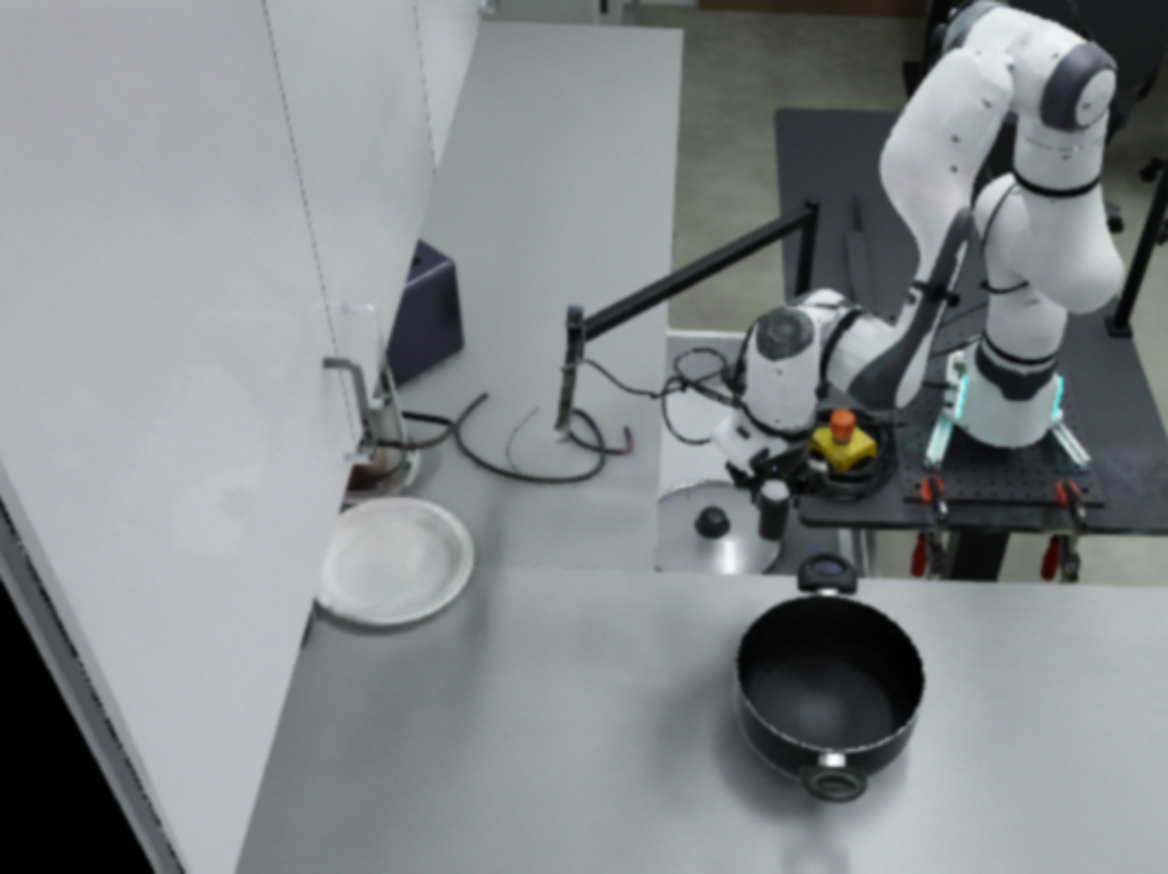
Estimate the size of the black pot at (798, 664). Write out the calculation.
True size: about 25.8 cm
Opposite edges: (758, 616), (902, 752)
Size in the image = sqrt((902 - 758)^2 + (752 - 616)^2) = 198 px
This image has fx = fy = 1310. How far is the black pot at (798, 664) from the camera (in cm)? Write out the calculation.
Depth = focal length * true size / size in the image = 1310 * 25.8 / 198 = 170.7 cm
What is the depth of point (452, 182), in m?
2.615
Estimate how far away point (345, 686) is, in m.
1.751
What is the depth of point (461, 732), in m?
1.706
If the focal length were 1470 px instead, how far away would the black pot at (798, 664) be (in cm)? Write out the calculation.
Depth = focal length * true size / size in the image = 1470 * 25.8 / 198 = 191.5 cm
